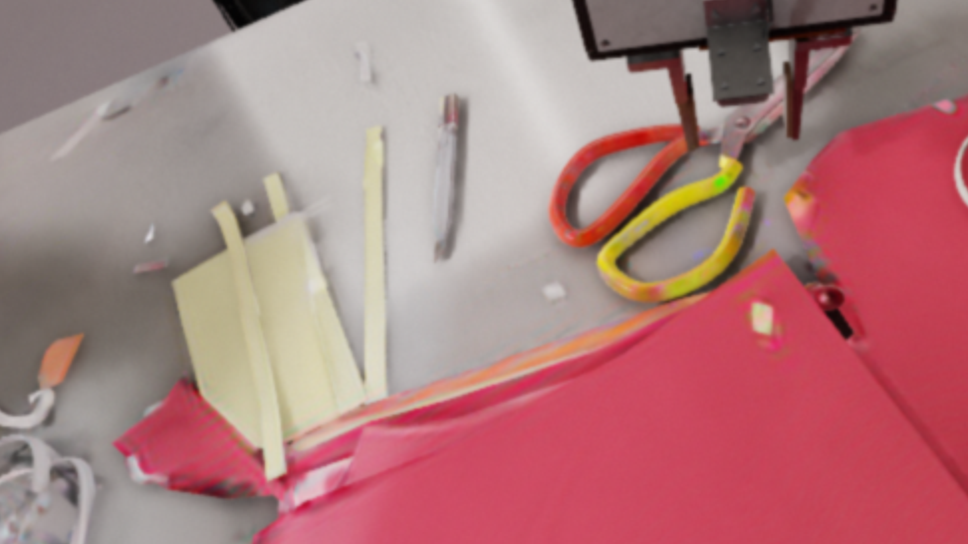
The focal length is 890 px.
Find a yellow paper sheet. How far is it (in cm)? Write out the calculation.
Pixel: (289, 335)
Endpoints: (264, 332), (314, 322)
Apparent size = √((314 − 264)² + (332 − 322)²) = 51 px
True size ≈ 3.3 cm
Depth = focal length × true size / apparent size = 890 × 3.3 / 51 = 57.6 cm
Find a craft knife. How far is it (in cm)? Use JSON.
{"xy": [447, 114], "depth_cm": 61.8}
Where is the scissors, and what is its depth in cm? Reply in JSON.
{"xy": [759, 118], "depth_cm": 56.2}
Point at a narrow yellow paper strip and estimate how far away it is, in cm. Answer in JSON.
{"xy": [379, 375], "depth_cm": 52.4}
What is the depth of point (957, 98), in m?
0.545
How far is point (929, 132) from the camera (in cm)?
53.6
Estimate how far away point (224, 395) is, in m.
0.536
